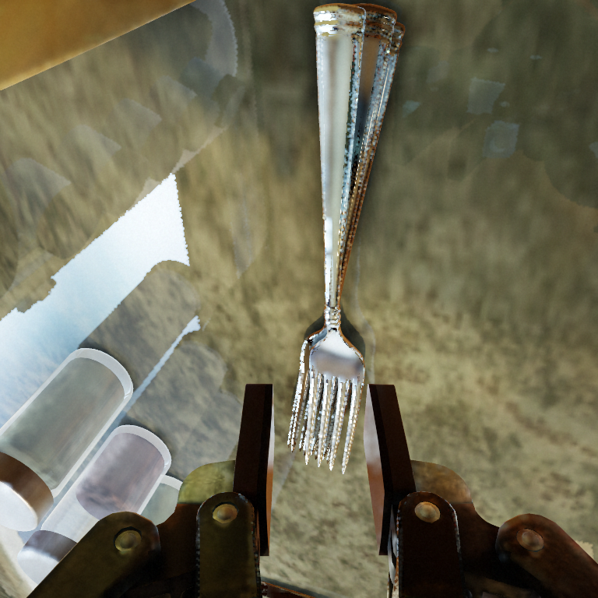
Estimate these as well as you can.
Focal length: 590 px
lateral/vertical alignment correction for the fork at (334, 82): right 0.6 centimeters and up 7.1 centimeters
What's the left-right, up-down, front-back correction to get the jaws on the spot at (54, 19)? left 5.6 centimeters, up 9.6 centimeters and forward 1.3 centimeters
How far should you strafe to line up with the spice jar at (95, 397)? left 11.1 centimeters
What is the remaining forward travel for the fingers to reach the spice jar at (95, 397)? approximately 11.3 centimeters
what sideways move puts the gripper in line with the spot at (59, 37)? left 5.6 centimeters
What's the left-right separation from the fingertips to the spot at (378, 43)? right 1.9 centimeters
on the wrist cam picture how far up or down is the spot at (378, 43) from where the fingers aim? up 8.3 centimeters
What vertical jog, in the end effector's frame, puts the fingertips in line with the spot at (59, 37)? up 9.2 centimeters
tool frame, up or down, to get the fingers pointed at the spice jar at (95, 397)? down
